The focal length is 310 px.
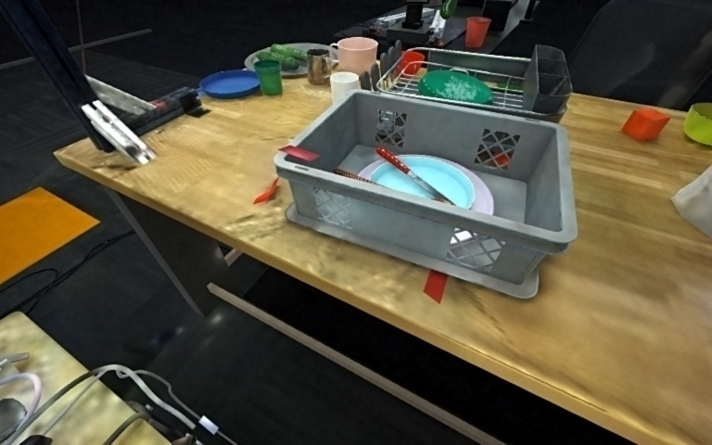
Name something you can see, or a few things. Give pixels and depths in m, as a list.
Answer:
- red cup (472, 34): 1.077 m
- cutlery caddy (546, 81): 0.592 m
- blue plate (223, 85): 0.939 m
- knife (424, 185): 0.555 m
- grey plastic bin (542, 218): 0.423 m
- green cup (270, 77): 0.845 m

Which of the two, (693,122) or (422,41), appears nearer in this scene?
(693,122)

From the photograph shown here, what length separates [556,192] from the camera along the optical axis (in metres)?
0.403

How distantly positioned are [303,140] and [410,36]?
0.847m

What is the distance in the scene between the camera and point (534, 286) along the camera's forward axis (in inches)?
16.40

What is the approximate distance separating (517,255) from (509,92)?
59.2 centimetres

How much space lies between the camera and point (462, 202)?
54.2 centimetres

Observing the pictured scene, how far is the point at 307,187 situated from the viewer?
0.459 m

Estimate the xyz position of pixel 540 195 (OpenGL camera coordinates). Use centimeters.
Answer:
(28.4, 4.2, -47.4)

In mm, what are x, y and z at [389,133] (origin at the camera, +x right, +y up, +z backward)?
(74, 195, -670)

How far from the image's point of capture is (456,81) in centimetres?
73.9

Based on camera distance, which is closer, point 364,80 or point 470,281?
point 470,281

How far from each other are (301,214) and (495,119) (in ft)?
1.240

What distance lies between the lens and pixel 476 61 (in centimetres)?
79.3

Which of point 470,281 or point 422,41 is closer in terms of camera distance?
point 470,281

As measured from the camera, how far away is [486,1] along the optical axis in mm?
1153

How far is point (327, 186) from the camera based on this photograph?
428mm

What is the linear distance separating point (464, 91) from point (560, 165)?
357 mm
